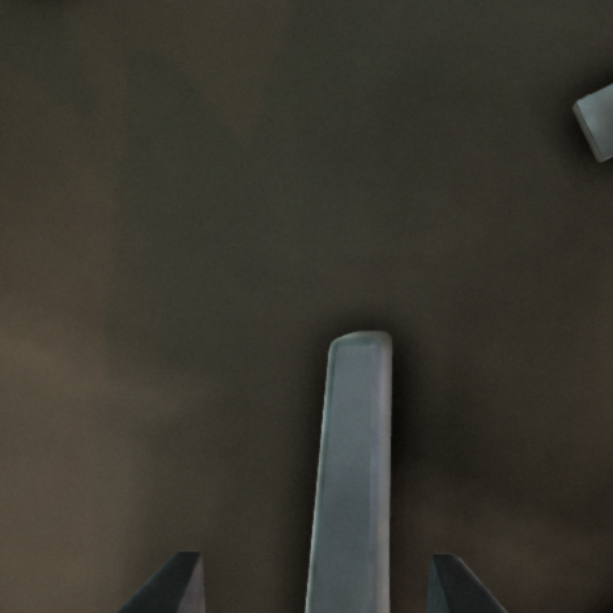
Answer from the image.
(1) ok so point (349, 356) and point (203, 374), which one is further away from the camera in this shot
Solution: point (203, 374)
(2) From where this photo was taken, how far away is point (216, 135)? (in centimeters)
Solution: approx. 15.2 centimetres
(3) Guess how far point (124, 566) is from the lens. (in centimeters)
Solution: approx. 15.6 centimetres
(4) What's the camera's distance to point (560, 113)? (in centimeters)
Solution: approx. 14.3 centimetres
